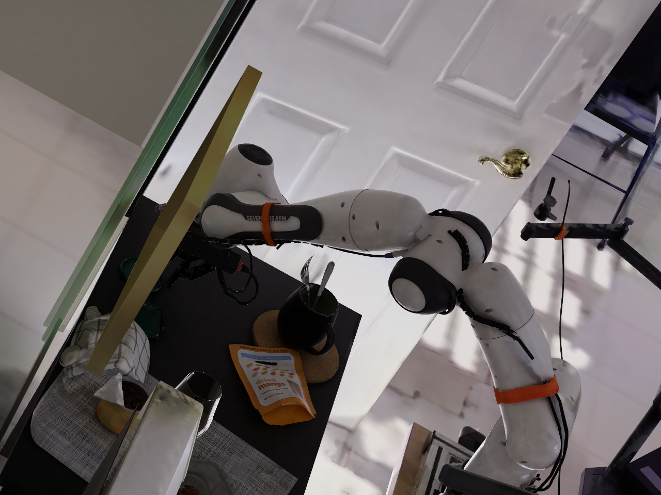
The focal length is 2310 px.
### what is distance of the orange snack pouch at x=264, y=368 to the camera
The depth is 4.31 m.

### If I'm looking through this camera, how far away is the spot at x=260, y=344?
Approximately 4.38 m.

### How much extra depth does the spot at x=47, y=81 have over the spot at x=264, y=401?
Looks like 1.68 m.

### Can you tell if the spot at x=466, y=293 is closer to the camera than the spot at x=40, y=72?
Yes.

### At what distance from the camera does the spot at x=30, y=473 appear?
3.86 m, roughly.

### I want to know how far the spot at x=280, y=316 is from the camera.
Around 4.39 m.

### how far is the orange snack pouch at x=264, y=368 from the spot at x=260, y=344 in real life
~0.08 m

